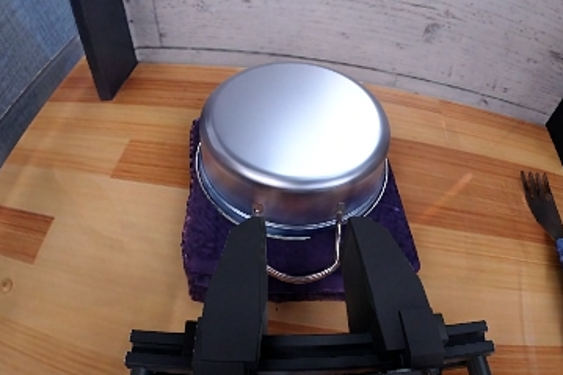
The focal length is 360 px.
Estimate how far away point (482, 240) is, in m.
0.166
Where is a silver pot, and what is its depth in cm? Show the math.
Pixel: (306, 120)
Edge pixels: (203, 106), (368, 213)
Span in pixels = sqrt((368 - 203)**2 + (213 - 106)**2) = 197 px
Physical span ~ 8.8 cm
Distance from the camera = focal length * physical span / span in pixels = 360 * 8.8 / 197 = 16.1 cm
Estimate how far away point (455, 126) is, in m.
0.212
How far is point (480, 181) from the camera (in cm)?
18.8
